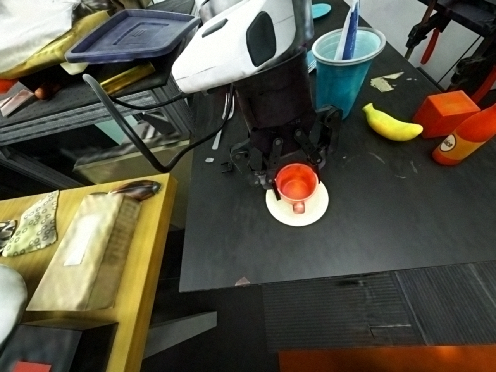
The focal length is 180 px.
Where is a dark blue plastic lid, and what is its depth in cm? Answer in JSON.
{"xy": [132, 24], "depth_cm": 55.3}
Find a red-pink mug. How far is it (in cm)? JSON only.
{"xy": [291, 177], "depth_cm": 29.8}
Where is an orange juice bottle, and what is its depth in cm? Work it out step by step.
Location: (467, 144)
Endpoints: (459, 124), (477, 147)
Size in the image = √((477 - 459)² + (147 - 124)²) = 29 px
True size ≈ 3.8 cm
Depth = focal length × true size / size in the image = 180 × 3.8 / 29 = 23.6 cm
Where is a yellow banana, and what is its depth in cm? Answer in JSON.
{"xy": [376, 120], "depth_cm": 30.8}
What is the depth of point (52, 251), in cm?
32.3
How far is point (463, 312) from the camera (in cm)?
71.1
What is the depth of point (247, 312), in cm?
86.7
